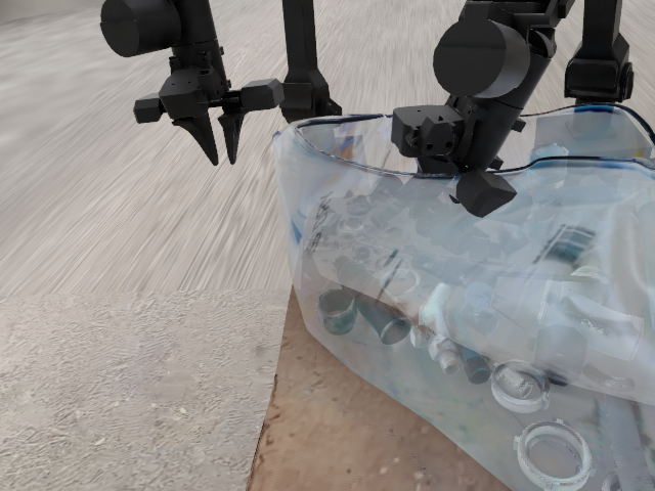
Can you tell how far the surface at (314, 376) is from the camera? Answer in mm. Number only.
511
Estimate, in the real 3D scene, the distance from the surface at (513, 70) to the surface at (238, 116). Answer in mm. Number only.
339
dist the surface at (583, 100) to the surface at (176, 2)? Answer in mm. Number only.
616
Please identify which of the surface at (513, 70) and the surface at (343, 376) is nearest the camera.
surface at (513, 70)
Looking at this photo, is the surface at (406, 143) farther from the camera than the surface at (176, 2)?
no
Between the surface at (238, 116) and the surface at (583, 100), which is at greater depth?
surface at (583, 100)
